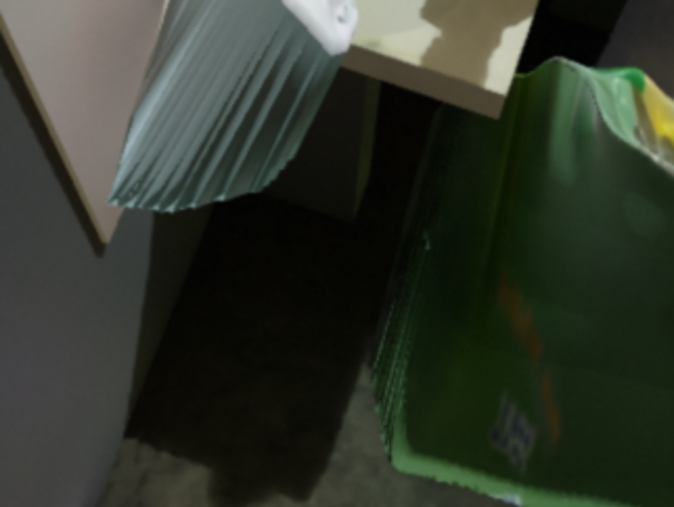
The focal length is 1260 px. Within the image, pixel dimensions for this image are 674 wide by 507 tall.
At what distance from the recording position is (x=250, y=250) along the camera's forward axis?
8.201 feet

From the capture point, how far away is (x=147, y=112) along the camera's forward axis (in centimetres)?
169.7

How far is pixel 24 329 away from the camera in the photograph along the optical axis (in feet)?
5.187

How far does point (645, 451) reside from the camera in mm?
2226

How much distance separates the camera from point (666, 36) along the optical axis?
266.7cm

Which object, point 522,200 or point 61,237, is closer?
point 61,237

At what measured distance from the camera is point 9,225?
141.0cm

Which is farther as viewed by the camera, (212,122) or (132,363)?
(132,363)

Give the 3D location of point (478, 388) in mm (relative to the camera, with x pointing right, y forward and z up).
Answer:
(247, 2202, -236)

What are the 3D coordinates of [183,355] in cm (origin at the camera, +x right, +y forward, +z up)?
(-29.6, 242.9, -19.6)

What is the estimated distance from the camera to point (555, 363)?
2129mm

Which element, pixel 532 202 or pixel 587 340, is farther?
pixel 587 340

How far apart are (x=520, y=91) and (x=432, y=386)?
1.965 ft

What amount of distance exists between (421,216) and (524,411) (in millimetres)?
386

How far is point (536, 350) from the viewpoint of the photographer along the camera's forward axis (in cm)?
211.9

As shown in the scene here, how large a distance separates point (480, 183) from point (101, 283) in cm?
61.7

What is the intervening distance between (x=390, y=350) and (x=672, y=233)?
0.633 m
